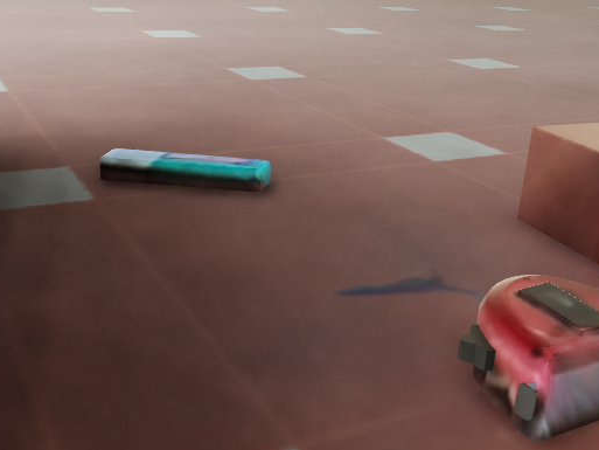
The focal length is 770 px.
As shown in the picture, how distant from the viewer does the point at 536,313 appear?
270 mm

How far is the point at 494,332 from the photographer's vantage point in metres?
0.269

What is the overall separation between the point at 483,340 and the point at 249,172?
22.4cm

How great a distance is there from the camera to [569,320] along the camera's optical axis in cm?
26.2

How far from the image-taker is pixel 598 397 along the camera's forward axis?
0.260 m

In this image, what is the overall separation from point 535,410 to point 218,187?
267mm

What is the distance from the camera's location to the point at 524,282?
29.4cm

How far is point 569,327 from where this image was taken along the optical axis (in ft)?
0.856

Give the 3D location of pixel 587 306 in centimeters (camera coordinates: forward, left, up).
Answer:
(27.2, -10.0, -2.8)

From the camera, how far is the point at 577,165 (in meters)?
0.399

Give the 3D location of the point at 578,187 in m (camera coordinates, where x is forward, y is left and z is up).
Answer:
(0.400, -0.143, 0.019)

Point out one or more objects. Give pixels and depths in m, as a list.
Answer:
- red tape measure [542, 340]: 0.253 m
- teal rectangular bar [131, 171]: 0.466 m

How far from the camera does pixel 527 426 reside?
25.3cm

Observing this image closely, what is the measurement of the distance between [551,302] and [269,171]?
0.785 feet
